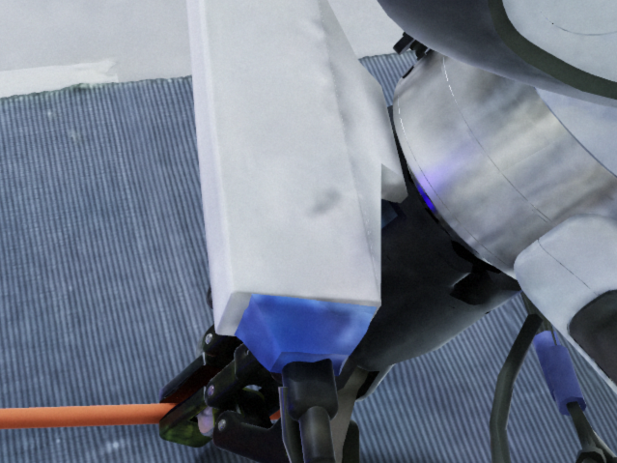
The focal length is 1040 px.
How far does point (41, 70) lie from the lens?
601 millimetres

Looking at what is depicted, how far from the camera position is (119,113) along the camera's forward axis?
581 millimetres

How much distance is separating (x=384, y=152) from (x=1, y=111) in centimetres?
33.5

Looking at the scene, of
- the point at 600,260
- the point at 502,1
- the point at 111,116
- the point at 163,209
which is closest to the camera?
the point at 502,1

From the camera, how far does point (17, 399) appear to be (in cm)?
46.2

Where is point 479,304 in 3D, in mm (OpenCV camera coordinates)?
(54, 23, 330)

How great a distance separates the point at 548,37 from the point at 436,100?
0.297 ft

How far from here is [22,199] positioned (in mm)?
536

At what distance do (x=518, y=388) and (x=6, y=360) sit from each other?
238 mm

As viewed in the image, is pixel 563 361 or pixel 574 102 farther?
pixel 563 361

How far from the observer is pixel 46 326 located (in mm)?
488

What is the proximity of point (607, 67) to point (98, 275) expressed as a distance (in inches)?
13.35

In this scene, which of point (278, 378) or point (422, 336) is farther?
point (278, 378)

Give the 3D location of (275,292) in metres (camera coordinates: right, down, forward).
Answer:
(-0.008, 0.014, 0.247)

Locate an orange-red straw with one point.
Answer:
(109, 418)

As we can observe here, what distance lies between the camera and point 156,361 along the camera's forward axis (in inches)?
18.98

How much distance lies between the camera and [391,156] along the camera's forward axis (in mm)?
308

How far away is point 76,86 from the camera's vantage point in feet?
1.933
